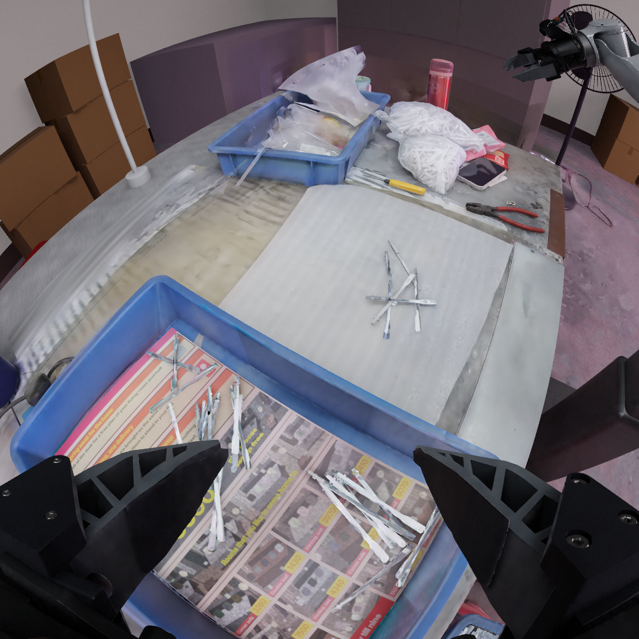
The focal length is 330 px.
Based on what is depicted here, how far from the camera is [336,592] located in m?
0.23

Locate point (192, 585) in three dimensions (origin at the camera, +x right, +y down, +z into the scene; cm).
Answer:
(-12.6, 26.4, 23.2)

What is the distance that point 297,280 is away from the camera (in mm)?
447

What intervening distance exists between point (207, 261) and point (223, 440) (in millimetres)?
280

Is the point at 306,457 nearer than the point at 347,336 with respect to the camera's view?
Yes

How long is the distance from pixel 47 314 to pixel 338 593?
603 millimetres

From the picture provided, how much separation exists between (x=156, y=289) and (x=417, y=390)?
329mm

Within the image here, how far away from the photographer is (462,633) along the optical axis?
27.4 cm

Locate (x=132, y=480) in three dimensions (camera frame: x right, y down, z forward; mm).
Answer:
(-58, 50, 81)

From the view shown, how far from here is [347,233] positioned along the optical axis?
0.50m

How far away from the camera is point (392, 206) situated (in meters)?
0.54

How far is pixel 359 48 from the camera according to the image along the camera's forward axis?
549 mm

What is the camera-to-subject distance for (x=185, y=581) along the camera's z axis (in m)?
0.23

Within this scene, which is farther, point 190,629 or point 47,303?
point 47,303

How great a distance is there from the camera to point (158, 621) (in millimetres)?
163

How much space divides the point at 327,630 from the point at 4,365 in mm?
563
